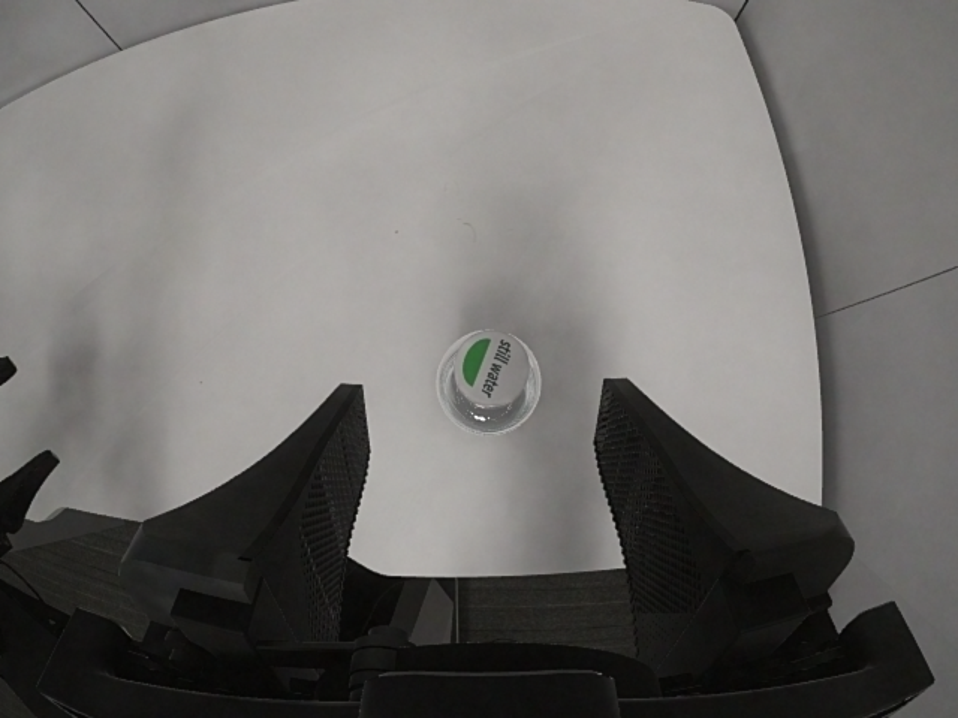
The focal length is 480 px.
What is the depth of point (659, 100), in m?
0.41
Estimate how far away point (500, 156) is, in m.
0.40
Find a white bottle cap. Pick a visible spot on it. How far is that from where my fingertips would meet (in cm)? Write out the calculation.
Where the fingertips would meet: at (481, 415), depth ≈ 12.3 cm
White bottle cap: at (490, 367), depth ≈ 19.2 cm
Ahead = object depth − fingertip depth = 19.2 − 12.3 = 6.9 cm
Right of the fingertips ≈ 0.4 cm
Down from the fingertips ≈ -1.1 cm
Distance = √(ahead² + right² + down²) = √(6.9² + 0.4² + (-1.1)²) = 7.0 cm
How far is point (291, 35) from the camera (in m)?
0.42
